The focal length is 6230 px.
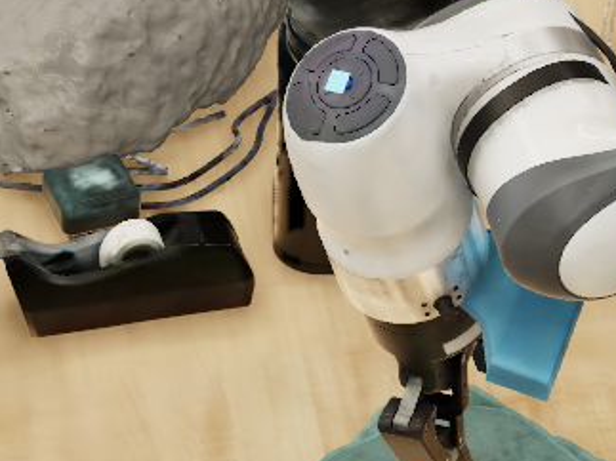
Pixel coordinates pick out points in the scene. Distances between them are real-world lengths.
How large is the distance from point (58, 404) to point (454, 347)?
0.464m

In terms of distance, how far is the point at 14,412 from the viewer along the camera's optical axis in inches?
152.44

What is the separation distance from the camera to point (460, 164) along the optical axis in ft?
11.032

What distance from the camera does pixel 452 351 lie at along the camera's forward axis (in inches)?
137.17

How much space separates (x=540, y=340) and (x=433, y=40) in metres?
0.189

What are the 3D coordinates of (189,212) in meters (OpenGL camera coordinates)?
(-0.075, 0.011, -3.954)

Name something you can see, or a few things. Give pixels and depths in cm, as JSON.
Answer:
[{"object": "black tape dispenser", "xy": [168, 284], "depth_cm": 392.9}, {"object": "small dark teal block", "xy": [82, 200], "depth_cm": 399.6}]

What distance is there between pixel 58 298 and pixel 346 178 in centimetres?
61.1

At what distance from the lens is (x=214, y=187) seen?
404.6 centimetres

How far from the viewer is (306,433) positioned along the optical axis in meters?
3.861

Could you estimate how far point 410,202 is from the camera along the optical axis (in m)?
3.355

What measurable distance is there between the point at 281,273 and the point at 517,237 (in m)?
0.688

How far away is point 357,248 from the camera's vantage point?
11.142 ft

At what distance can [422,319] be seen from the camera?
3.442m

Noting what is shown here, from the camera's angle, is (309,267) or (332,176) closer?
(332,176)

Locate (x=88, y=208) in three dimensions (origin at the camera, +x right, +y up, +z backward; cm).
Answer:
(-14.1, 1.4, -399.5)
